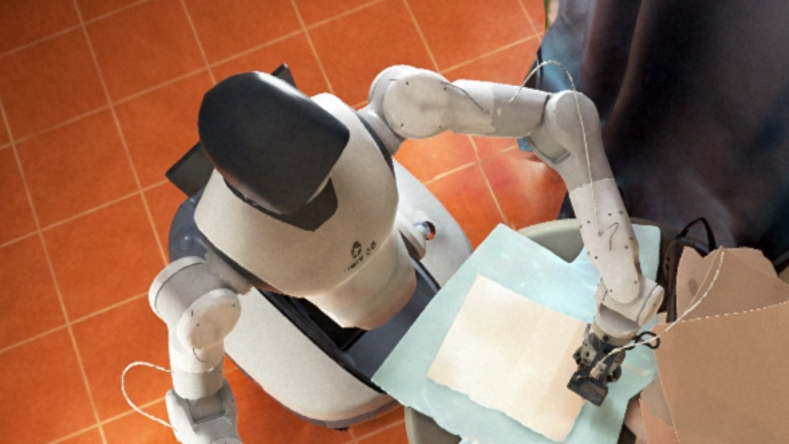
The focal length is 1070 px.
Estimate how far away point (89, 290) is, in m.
2.908
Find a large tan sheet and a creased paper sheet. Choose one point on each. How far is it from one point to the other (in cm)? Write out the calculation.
Large tan sheet: at (737, 377), depth ≈ 196.4 cm
Creased paper sheet: at (523, 358), depth ≈ 203.7 cm
Offset in the image plane ≈ 38.5 cm
Depth offset = 203.7 - 196.4 = 7.3 cm
Total distance = √(offset in the image plane² + depth offset²) = √(38.5² + 7.3²) = 39.2 cm
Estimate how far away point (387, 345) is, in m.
2.544
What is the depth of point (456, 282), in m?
2.102
